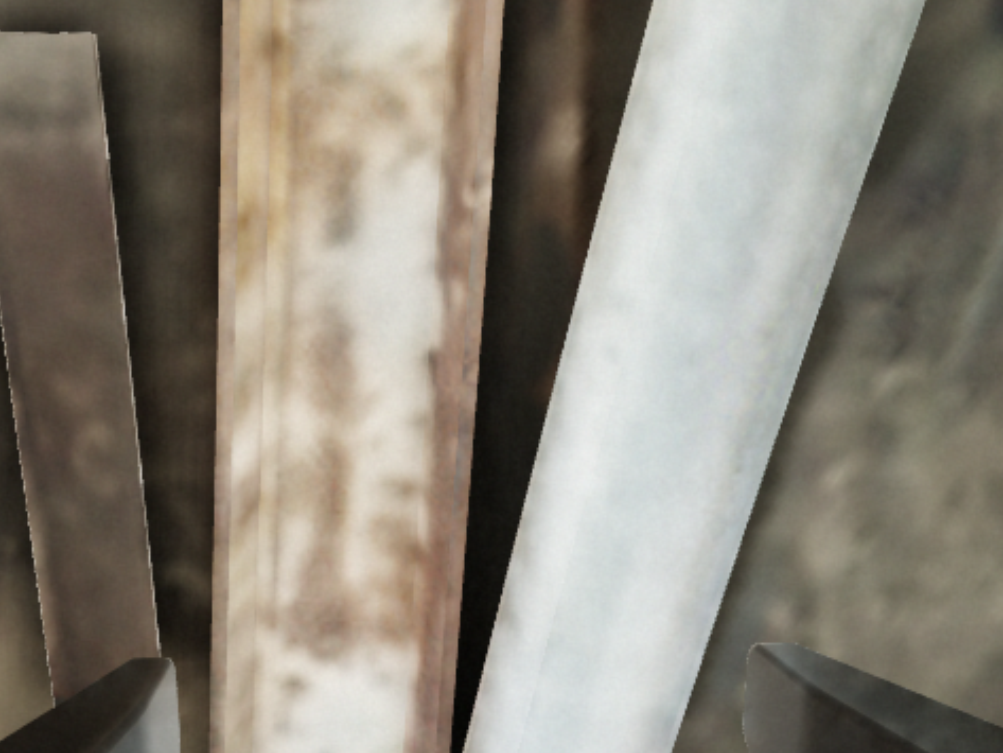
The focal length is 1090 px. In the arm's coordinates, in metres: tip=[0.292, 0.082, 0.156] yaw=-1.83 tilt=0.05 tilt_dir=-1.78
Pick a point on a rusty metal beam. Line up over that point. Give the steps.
Rusty metal beam: pixel (348, 465)
Spot straight below the gripper: (388, 462)
Error right in the picture ≈ -0.007 m
Error up in the picture ≈ -0.001 m
Picture right, in the arm's axes = (cos(yaw), sin(yaw)) = (cos(-1.83), sin(-1.83)) = (-0.256, -0.967)
Picture up, in the arm's axes = (-sin(yaw), cos(yaw)) = (0.967, -0.256)
Move = error right × picture right + error up × picture up = -0.007 × (-0.256, -0.967) + (-0.001) × (0.967, -0.256) = (0.001, 0.007) m
Goal = tip + move = (0.292, 0.082) + (0.001, 0.007) = (0.293, 0.089) m
Distance to move = √(0.001² + 0.007²) = 0.007 m
Already lined up (within 0.02 m)? 0.007 < 0.02, so yes
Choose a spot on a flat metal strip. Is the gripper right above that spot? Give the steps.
Flat metal strip: pixel (39, 113)
Spot straight below the gripper: (388, 462)
Error right in the picture ≈ -0.053 m
Error up in the picture ≈ 0.058 m
Picture right, in the arm's axes = (cos(yaw), sin(yaw)) = (cos(-1.83), sin(-1.83)) = (-0.256, -0.967)
Picture up, in the arm's axes = (-sin(yaw), cos(yaw)) = (0.967, -0.256)
Move = error right × picture right + error up × picture up = -0.053 × (-0.256, -0.967) + 0.058 × (0.967, -0.256) = (0.070, 0.036) m
Goal = tip + move = (0.292, 0.082) + (0.070, 0.036) = (0.362, 0.118) m
Distance to move = √(0.070² + 0.036²) = 0.079 m
Lined up (within 0.02 m)? 0.079 ≥ 0.02, so no
